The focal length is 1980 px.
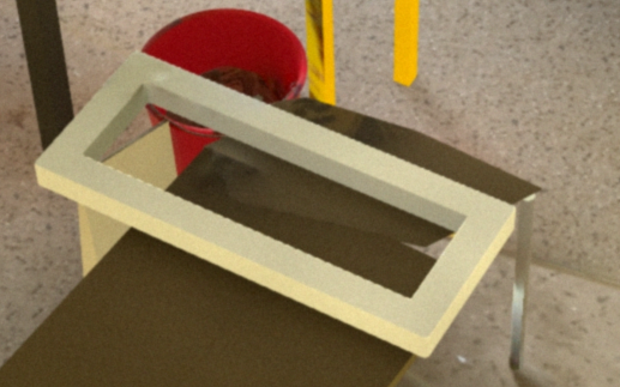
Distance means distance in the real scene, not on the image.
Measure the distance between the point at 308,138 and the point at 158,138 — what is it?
420mm

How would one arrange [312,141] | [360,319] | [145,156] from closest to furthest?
[360,319]
[312,141]
[145,156]

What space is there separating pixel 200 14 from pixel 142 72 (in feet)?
1.433

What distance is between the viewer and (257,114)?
270.3 cm

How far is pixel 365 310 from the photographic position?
247.8cm

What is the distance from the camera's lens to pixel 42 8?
9.790 ft

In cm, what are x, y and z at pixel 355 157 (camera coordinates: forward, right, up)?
(264.8, 6.1, 4.8)

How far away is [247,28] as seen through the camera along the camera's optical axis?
3192 mm

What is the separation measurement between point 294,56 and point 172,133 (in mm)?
242

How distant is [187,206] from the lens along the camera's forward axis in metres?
2.597

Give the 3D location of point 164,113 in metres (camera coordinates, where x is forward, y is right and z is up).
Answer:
(3.232, -0.237, 0.131)

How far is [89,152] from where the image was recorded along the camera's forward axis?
267.6 centimetres

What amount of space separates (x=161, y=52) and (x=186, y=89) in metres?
0.442

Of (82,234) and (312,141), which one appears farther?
(82,234)

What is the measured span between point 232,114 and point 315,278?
31.0 cm

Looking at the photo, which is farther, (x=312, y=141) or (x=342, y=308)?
(x=312, y=141)

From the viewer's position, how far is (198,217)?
258.5 centimetres

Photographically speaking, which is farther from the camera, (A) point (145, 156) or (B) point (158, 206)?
(A) point (145, 156)

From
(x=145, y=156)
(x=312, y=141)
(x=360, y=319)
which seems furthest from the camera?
(x=145, y=156)

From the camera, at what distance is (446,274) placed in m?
2.513

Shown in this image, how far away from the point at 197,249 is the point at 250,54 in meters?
0.713

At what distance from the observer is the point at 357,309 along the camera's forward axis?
8.141 feet

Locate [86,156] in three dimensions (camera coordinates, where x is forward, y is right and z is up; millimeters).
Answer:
(2674, -301, 50)
